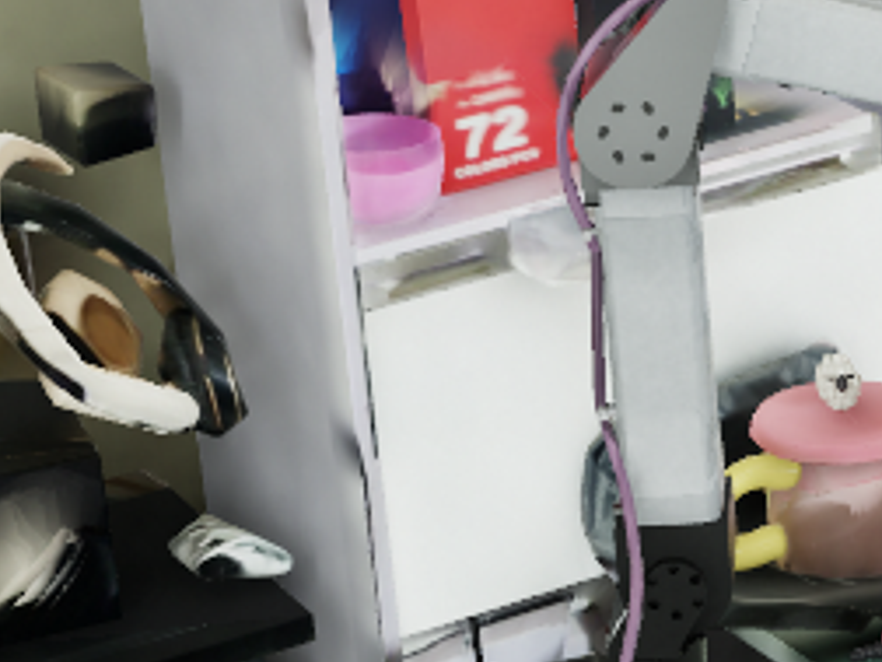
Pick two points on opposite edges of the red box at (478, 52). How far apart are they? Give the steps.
Physical size ≈ 10.7 cm
Endpoints: (409, 62), (577, 40)
Apparent size = sqrt((577 - 409)^2 + (62 - 40)^2) = 169 px
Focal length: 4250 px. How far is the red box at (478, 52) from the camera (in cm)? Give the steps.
Distance = focal length * physical size / apparent size = 4250 * 10.7 / 169 = 269.1 cm
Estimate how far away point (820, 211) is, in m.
2.643
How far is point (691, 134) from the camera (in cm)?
219.4
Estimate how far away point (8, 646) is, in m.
2.560
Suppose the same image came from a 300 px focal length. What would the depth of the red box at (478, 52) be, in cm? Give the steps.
Distance = focal length * physical size / apparent size = 300 * 10.7 / 169 = 19.0 cm
